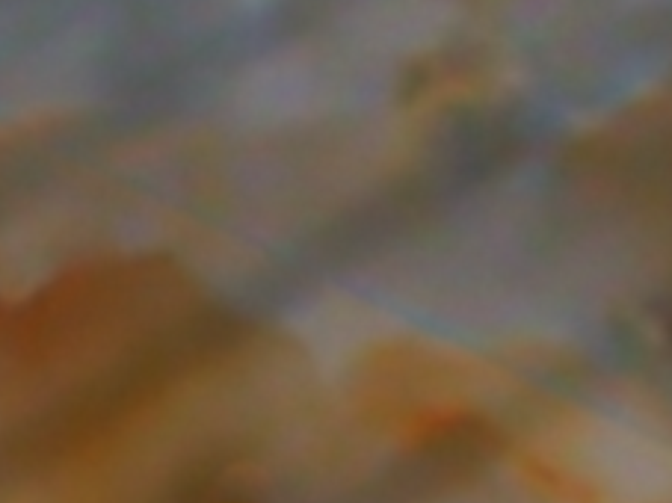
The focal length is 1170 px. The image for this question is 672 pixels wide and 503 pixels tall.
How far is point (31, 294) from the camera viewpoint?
0.657 feet

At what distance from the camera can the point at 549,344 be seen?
0.21 meters

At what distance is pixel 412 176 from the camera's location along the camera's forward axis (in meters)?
0.21

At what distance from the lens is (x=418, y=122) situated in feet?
0.68

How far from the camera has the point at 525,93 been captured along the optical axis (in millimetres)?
208

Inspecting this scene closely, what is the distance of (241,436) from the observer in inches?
7.92
